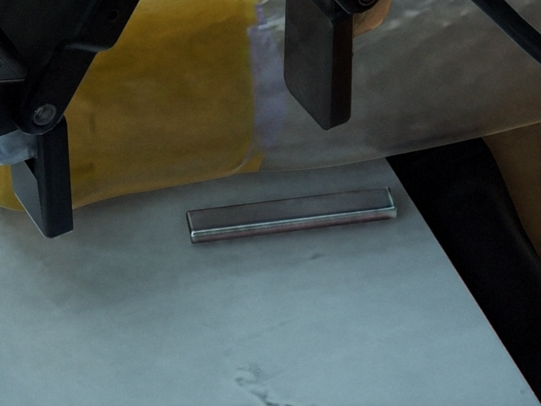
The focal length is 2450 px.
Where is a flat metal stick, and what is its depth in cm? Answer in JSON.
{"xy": [368, 207], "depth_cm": 68.6}
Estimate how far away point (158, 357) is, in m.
0.648
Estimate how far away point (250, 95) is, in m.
0.671
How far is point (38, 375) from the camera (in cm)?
64.3
